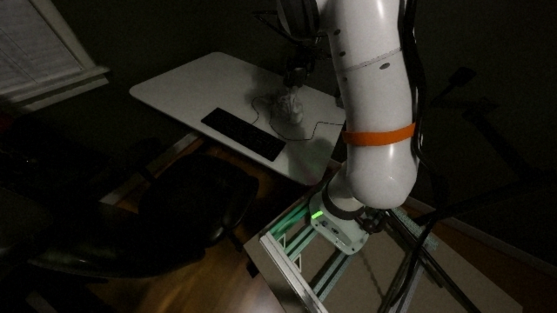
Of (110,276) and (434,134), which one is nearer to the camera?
(110,276)

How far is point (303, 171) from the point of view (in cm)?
76.3

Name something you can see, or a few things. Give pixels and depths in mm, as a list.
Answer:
- black keyboard (215, 118): 871 mm
- black office chair (166, 243): 460 mm
- grey white towel (288, 109): 943 mm

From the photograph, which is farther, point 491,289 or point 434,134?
point 434,134

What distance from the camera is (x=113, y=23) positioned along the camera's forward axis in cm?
81.1

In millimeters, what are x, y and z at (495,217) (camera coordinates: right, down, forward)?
(1686, 476, 1261)

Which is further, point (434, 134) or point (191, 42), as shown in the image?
point (191, 42)

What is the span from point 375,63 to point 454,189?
5.442 ft

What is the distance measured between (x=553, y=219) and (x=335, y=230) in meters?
1.741

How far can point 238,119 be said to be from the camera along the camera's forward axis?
884 millimetres

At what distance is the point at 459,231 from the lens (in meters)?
1.484

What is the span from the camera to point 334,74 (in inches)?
43.73

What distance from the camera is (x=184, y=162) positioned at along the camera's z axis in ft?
3.301

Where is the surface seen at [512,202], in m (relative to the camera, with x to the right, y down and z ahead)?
(1.623, 0.317, 1.128)

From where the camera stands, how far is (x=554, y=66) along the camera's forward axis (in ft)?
2.257

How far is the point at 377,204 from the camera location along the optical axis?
272 millimetres

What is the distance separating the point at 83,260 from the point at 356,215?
588 mm

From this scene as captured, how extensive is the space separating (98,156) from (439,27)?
1985 mm
